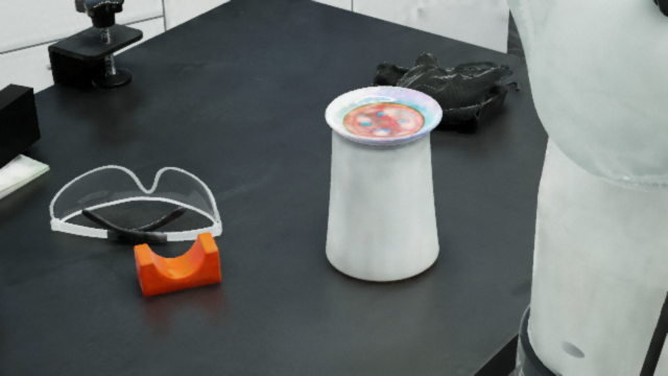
Query: How far off is the black cloth bag at x=473, y=101 from whoever took this picture? (Unit: m)
Result: The distance from the camera to the black cloth bag at x=473, y=101 is 1.207 metres.
Query: distance from camera to the black clamp at x=90, y=43? (Unit: m)
Result: The black clamp at x=90, y=43 sits 1.298 metres from the camera.
Query: If I'm looking through this camera, how far away is point x=196, y=217? (Unit: m)
Result: Point x=196, y=217 lies at roughly 1.087 metres from the camera.
Query: Work out how far the small dish at x=402, y=111 is from the camera's viewpoint. (Unit: m)
Result: The scene depth at the small dish at x=402, y=111 is 0.990 metres.
